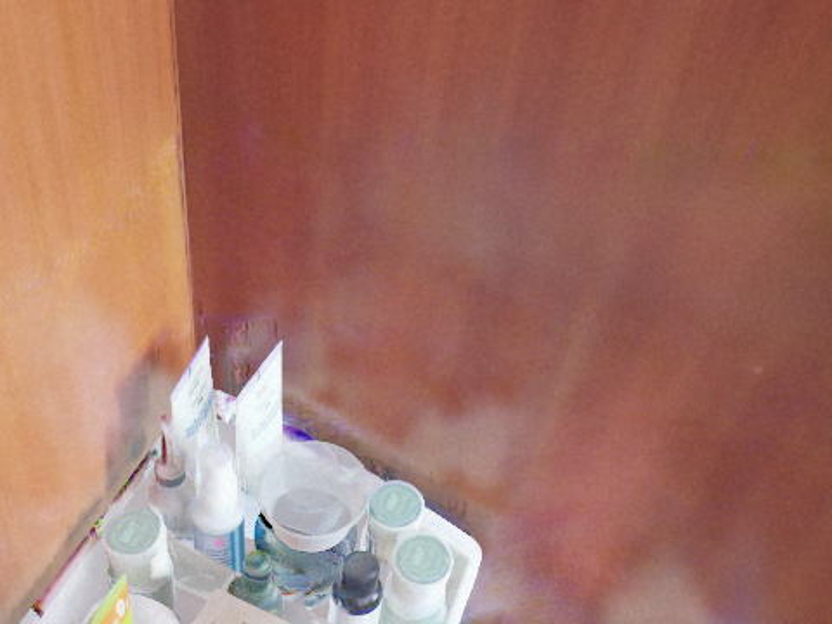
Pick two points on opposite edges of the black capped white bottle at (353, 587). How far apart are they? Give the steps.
Actual span ≈ 2.6 cm
Edges: (333, 585), (382, 590)
Span in pixels = √((382 - 333)² + (590 - 585)²) = 49 px
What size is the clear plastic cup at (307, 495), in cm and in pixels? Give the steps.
Actual span ≈ 6.1 cm
Edges: (273, 530), (349, 454)
Span in pixels = √((349 - 273)² + (530 - 454)²) = 107 px
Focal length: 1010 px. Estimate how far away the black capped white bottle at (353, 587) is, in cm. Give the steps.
Distance from the camera = focal length · actual span / span in pixels = 1010 · 2.6 / 49 = 53.6 cm
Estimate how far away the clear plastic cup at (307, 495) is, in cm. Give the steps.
Distance from the camera = focal length · actual span / span in pixels = 1010 · 6.1 / 107 = 57.6 cm
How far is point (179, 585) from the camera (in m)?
0.582
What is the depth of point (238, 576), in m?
0.547
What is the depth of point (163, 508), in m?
0.534
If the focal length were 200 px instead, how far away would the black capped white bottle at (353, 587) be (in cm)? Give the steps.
Distance from the camera = focal length · actual span / span in pixels = 200 · 2.6 / 49 = 10.6 cm
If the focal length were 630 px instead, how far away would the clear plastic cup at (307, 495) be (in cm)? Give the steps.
Distance from the camera = focal length · actual span / span in pixels = 630 · 6.1 / 107 = 35.9 cm
